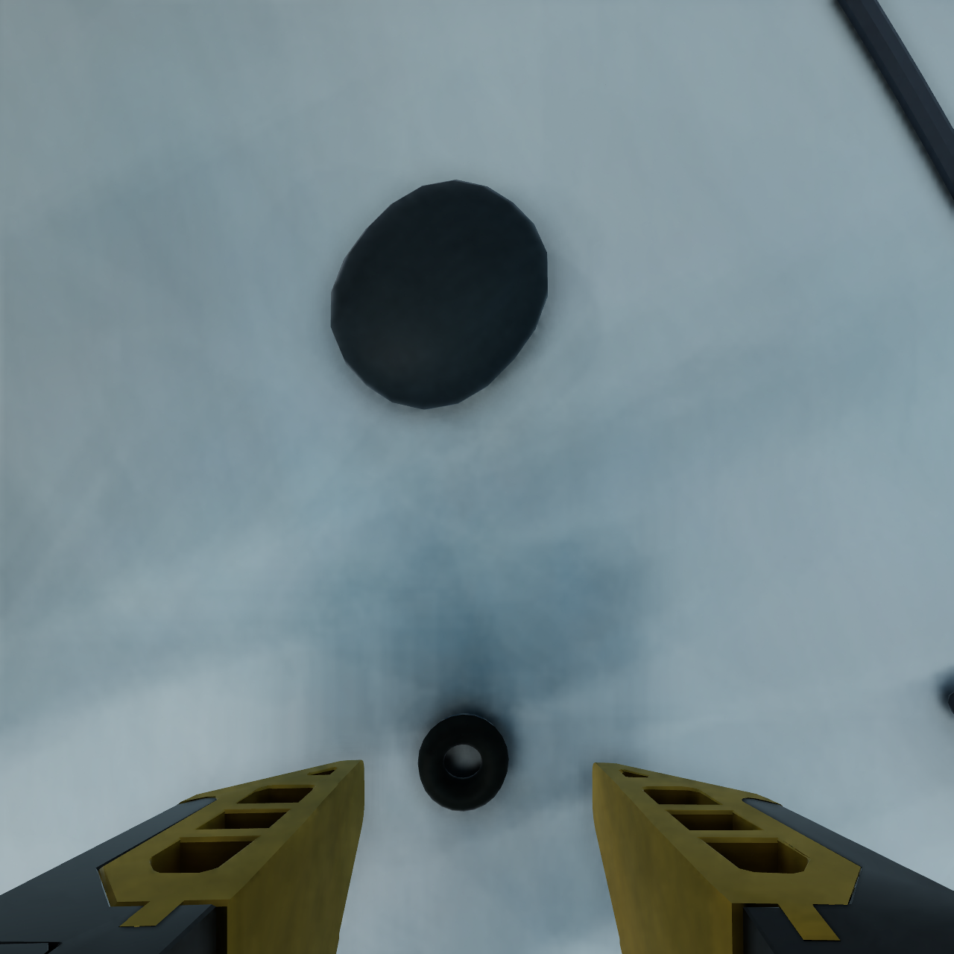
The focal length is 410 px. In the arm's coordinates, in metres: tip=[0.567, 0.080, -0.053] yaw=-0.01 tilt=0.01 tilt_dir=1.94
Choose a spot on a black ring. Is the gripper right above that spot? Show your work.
Black ring: at (493, 754)
Spot straight below the gripper: (478, 747)
Error right in the picture ≈ 0.004 m
Error up in the picture ≈ 0.002 m
Picture right, in the arm's axes = (cos(yaw), sin(yaw)) = (cos(-0.01), sin(-0.01)) = (1.000, -0.010)
Picture up, in the arm's axes = (-sin(yaw), cos(yaw)) = (0.010, 1.000)
Move = error right * picture right + error up * picture up = 0.004 * (1.000, -0.010) + 0.002 * (0.010, 1.000) = (0.004, 0.002) m
Goal = tip + move = (0.567, 0.080) + (0.004, 0.002) = (0.571, 0.082) m
Distance to move = sqrt(0.004^2 + 0.002^2) = 0.004 m
Lined up (within 0.02 m)? 0.004 < 0.02, so yes
